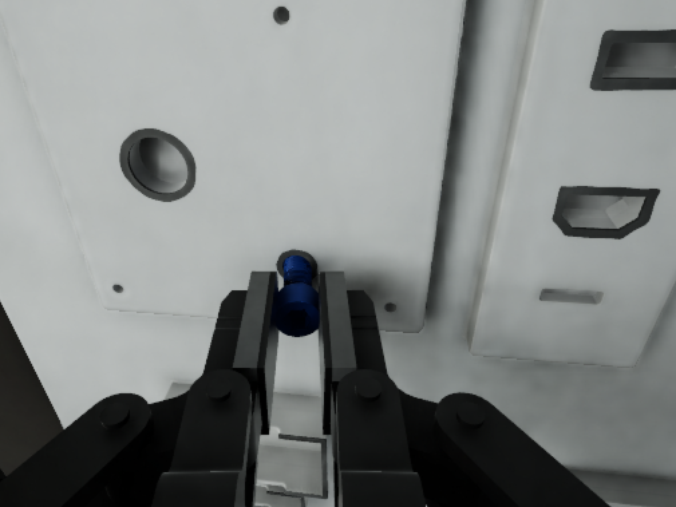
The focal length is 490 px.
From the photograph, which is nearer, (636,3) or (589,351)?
(636,3)

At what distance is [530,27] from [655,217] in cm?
5.8

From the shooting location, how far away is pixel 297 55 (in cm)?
11.4

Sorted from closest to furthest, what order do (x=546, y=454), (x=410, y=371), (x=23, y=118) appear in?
1. (x=546, y=454)
2. (x=23, y=118)
3. (x=410, y=371)

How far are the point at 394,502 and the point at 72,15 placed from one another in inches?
4.86

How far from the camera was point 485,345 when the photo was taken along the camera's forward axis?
0.159 meters

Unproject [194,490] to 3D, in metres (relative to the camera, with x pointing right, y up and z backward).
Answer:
(-0.021, -0.035, -0.072)

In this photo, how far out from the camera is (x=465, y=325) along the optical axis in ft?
0.543

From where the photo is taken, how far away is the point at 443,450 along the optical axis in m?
0.091

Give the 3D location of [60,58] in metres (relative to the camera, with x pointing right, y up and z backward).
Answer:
(-0.069, 0.049, -0.119)

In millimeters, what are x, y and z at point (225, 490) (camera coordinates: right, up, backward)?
(-17, -35, -72)

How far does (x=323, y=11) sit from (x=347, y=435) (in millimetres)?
88

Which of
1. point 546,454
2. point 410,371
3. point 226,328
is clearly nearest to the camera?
point 546,454

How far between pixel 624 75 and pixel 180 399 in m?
0.119

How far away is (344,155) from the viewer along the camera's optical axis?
0.416ft

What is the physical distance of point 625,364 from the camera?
0.516 feet

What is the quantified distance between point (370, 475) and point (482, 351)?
0.306ft

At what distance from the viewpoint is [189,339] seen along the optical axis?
0.599 feet

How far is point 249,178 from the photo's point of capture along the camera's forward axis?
0.436 feet

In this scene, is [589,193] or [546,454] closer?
[546,454]

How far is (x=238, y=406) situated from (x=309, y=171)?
6.5 centimetres

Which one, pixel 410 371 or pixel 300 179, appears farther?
pixel 410 371

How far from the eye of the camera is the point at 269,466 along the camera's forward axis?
207 millimetres
